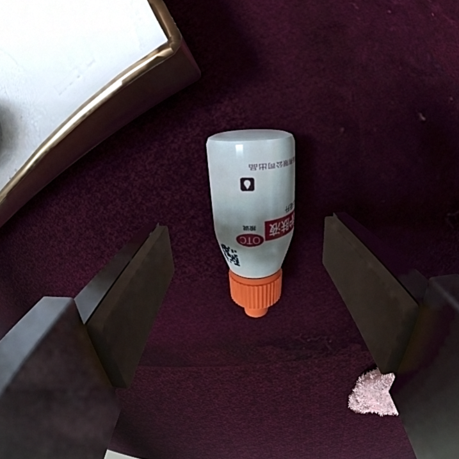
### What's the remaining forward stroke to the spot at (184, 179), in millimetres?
Around 37 mm.

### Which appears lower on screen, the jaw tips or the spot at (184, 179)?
The jaw tips.

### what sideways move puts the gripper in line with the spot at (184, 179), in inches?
Left: 1.0 in.

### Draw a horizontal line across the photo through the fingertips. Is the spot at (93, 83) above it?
Yes.

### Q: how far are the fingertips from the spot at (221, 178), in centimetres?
Around 2.1 cm.

